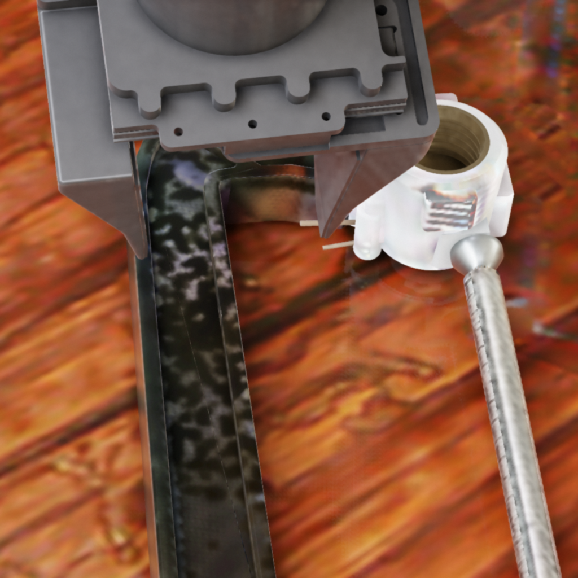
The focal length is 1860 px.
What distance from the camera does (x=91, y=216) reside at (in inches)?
27.56

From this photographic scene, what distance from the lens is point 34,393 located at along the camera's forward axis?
2.131 feet

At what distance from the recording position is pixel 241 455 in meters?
0.607

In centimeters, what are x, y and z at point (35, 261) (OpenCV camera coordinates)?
(-9.3, -1.0, 68.6)

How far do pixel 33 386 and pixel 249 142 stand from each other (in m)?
0.187

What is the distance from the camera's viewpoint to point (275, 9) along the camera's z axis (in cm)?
47.4

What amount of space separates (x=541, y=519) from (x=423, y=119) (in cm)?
14.8

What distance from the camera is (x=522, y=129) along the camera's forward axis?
2.406ft

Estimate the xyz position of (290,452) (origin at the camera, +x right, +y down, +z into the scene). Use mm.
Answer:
(0, 56, 637)

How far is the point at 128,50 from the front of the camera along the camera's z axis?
19.48 inches

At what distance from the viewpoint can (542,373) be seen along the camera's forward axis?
660 millimetres

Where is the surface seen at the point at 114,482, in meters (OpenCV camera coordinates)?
(-0.059, 0.065, 0.628)

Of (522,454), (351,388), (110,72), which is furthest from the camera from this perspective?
(351,388)

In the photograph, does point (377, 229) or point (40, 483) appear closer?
point (40, 483)

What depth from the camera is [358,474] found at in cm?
63.2

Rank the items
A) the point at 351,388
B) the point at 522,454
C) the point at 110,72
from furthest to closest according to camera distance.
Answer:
the point at 351,388 → the point at 522,454 → the point at 110,72

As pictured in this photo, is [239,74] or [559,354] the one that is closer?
[239,74]

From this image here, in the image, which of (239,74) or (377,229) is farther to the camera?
(377,229)

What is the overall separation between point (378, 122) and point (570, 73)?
257 mm

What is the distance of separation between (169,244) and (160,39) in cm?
17.8

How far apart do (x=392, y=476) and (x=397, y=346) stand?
55 mm

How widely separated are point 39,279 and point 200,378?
3.39 inches

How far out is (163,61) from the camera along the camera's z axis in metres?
0.495
